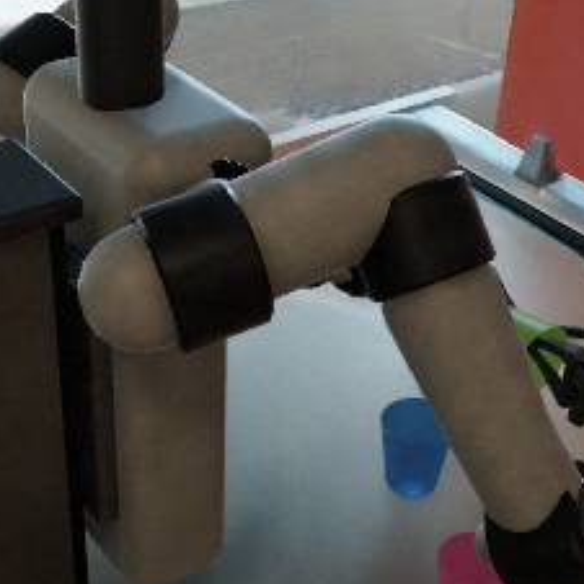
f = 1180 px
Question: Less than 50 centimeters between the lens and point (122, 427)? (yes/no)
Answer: no

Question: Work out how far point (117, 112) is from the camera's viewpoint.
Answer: 79.9 centimeters

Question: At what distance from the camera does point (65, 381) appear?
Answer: 86.4 centimeters

